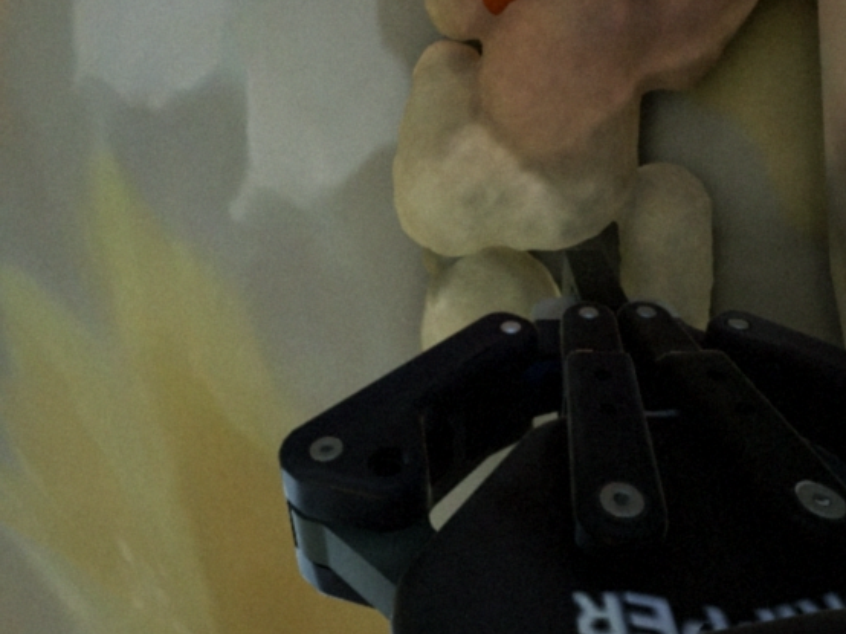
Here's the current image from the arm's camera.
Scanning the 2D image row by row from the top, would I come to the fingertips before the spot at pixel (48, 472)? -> Yep
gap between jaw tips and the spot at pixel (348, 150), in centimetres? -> Around 11.7 centimetres
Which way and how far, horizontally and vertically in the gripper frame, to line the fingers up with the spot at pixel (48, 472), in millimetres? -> Left by 307 millimetres and down by 192 millimetres
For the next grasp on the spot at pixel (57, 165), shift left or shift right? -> Left
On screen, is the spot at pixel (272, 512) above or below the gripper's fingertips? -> Below
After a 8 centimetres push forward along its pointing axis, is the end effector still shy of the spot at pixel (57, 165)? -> Yep
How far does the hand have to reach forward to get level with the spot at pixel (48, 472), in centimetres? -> Around 12.1 centimetres
